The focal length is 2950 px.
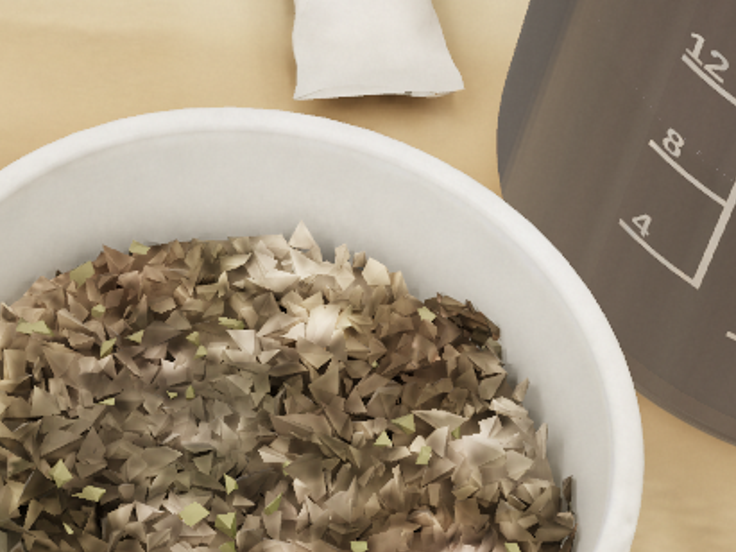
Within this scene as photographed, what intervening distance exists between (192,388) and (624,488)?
0.165 ft

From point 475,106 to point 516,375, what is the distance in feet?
0.27

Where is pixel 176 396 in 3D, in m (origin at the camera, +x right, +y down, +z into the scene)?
(-0.021, 0.013, 0.321)

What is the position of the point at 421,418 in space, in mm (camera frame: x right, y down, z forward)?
(6, 15, 319)

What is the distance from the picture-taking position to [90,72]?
397mm

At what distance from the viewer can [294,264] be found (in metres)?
0.33

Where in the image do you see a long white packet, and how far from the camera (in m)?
(366, 11), 0.397 m

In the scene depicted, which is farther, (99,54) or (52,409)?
(99,54)

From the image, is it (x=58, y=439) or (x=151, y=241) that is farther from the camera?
(x=151, y=241)

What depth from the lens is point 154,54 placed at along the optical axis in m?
0.40

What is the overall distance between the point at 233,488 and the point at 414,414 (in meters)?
0.02

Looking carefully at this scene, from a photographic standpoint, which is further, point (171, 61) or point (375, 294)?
point (171, 61)

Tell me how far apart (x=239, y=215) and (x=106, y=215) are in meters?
0.02

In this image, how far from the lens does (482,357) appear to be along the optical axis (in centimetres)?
32.6

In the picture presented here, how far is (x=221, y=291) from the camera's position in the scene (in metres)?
0.33

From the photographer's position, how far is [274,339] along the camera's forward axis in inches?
12.83

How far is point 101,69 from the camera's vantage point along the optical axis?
0.40 metres

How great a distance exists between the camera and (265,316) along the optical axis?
330mm
